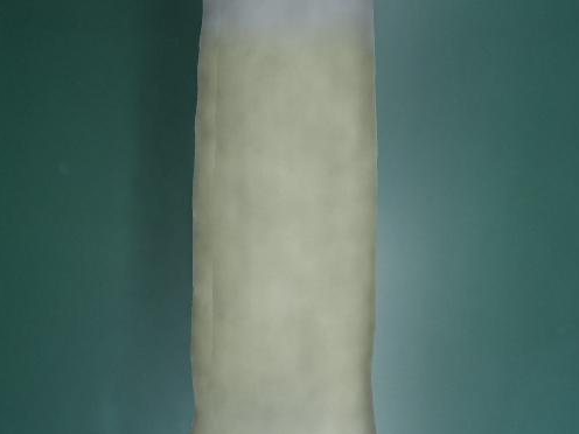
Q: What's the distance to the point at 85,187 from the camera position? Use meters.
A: About 0.394 meters.
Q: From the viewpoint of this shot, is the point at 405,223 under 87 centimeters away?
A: yes
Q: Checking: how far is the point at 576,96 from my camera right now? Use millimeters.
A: It's about 397 millimeters away.
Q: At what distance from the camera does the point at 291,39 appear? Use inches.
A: I'd estimate 6.5 inches.
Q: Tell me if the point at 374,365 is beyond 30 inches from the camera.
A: no
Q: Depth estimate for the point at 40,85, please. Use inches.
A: Roughly 15.3 inches.
